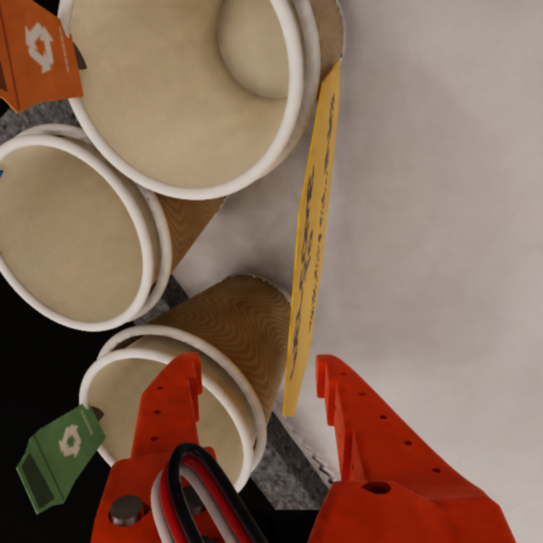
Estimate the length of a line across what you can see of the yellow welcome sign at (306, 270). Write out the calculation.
True size ≈ 12.2 cm
Opposite edges: (291, 416), (327, 73)
Size in the image = √((327 − 291)² + (416 − 73)²) = 345 px
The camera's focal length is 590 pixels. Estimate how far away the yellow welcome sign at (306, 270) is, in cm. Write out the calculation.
Depth = focal length × true size ÷ size in the image = 590 × 12.2 ÷ 345 = 20.9 cm
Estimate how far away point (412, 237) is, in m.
0.276
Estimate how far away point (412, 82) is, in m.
0.248
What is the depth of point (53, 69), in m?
0.174
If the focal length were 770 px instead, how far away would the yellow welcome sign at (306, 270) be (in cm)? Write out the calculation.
Depth = focal length × true size ÷ size in the image = 770 × 12.2 ÷ 345 = 27.2 cm
